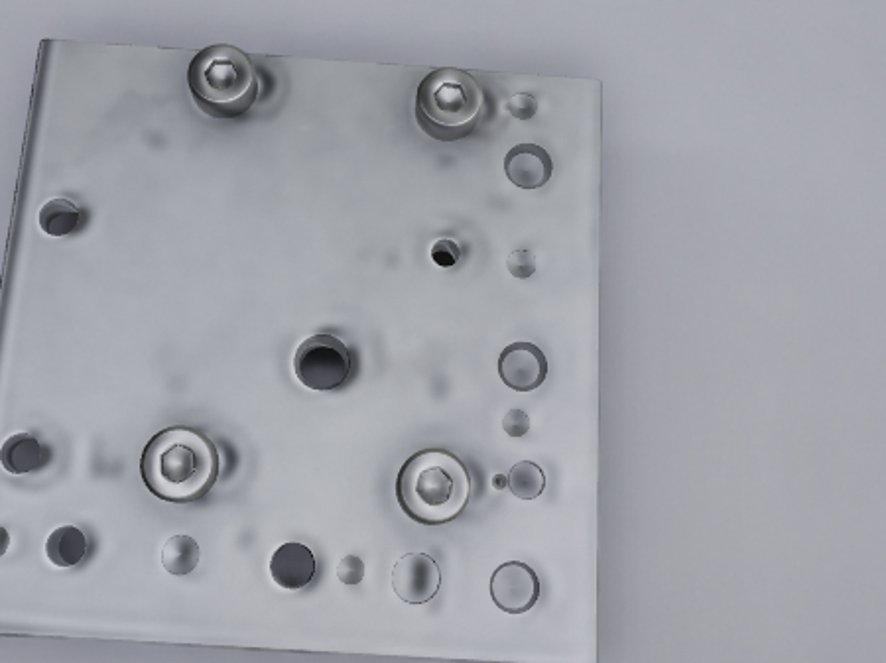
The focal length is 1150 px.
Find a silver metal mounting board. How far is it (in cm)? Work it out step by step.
Pixel: (217, 286)
Opposite edges: (270, 651), (304, 57)
Size in pixels = √((304 - 270)² + (651 - 57)²) = 595 px
True size ≈ 11.4 cm
Distance = focal length × true size / size in pixels = 1150 × 11.4 / 595 = 22.0 cm
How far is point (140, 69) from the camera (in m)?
0.236
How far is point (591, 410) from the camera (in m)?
0.220
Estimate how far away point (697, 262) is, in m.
0.266
